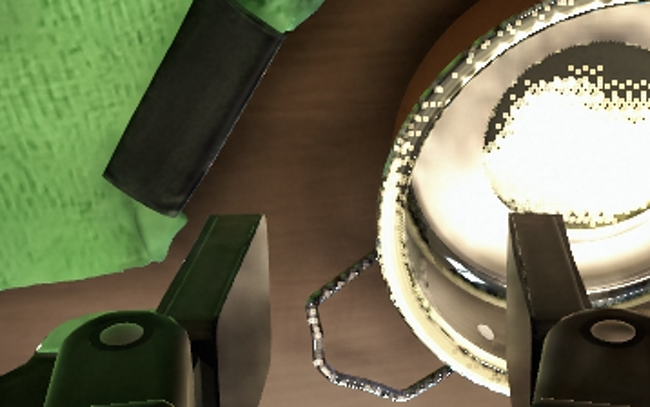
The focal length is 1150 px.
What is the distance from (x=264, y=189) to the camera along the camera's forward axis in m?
0.251

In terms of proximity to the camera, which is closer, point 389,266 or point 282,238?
point 389,266

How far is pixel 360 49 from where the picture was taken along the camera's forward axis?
234 mm

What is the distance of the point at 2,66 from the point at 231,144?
48mm

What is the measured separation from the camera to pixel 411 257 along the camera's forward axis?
0.238 metres

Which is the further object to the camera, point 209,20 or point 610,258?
point 610,258

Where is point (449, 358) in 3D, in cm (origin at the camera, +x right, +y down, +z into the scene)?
(2.6, 3.2, 23.9)

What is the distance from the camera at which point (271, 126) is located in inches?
9.54

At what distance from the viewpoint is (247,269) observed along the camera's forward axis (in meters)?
0.138

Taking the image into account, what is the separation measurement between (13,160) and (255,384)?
0.381 feet

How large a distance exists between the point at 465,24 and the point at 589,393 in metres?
0.136

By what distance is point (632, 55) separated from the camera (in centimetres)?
23.6

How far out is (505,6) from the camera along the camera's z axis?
0.706ft

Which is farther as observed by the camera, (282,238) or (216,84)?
(282,238)

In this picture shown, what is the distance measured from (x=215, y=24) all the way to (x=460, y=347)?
0.271 ft

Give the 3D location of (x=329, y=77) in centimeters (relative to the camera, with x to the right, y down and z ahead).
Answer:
(0.1, -2.6, 23.7)

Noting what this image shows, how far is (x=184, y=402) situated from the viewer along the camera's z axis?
0.098 m
